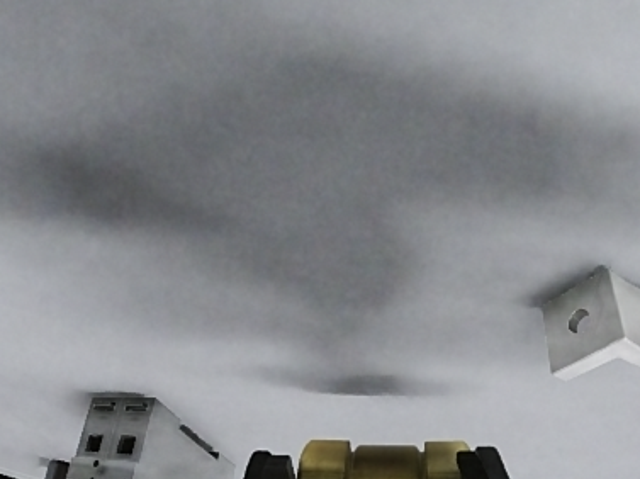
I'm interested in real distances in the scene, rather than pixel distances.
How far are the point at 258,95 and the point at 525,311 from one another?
0.086 meters

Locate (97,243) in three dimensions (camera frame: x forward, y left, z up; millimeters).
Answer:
(133, 58, 0)

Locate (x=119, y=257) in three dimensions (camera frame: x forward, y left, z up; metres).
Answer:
(0.136, 0.053, -0.004)

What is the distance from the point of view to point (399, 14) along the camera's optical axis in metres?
0.081

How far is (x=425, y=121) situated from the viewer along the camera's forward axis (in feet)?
0.314

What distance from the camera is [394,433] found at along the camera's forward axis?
0.197 m

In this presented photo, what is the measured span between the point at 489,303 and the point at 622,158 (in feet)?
0.172

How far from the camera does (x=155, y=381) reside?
0.614 feet

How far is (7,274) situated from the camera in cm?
14.9

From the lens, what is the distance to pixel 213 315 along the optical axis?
150 millimetres

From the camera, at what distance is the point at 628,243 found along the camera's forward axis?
10.9 cm

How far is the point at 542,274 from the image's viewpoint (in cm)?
12.1
